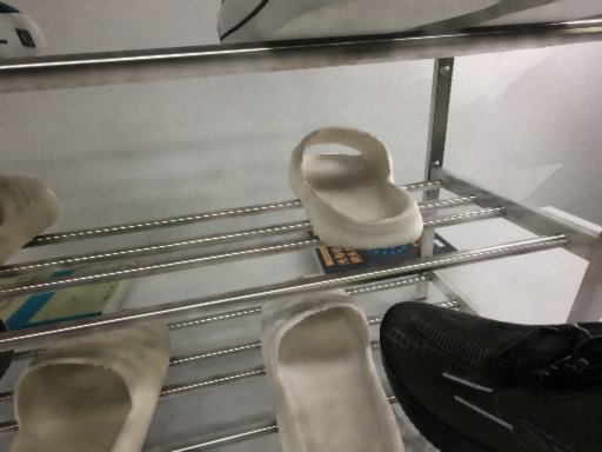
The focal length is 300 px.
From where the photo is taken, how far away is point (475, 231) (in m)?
0.69

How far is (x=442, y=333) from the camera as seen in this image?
198mm

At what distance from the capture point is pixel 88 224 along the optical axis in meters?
0.60

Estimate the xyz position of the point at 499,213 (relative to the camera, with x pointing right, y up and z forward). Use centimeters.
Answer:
(18.9, 1.2, 28.9)

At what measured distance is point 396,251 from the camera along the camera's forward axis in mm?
577

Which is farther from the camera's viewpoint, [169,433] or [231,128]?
[231,128]

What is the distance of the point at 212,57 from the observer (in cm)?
13.9

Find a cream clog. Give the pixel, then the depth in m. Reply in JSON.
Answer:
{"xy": [349, 185], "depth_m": 0.335}

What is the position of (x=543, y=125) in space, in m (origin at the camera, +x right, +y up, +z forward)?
(0.545, 0.226, 0.679)

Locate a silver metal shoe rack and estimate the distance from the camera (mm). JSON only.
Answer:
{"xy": [231, 57], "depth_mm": 140}

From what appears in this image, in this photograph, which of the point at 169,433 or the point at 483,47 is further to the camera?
the point at 169,433

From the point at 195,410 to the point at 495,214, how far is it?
39.1cm

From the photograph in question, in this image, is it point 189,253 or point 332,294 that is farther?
point 189,253

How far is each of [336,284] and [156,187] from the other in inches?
19.82

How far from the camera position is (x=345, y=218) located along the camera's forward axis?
22.5cm

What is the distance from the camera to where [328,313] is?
0.36 m

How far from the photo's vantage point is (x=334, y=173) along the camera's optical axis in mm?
390

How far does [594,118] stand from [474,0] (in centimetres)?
88.7

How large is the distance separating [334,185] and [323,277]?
0.504ft
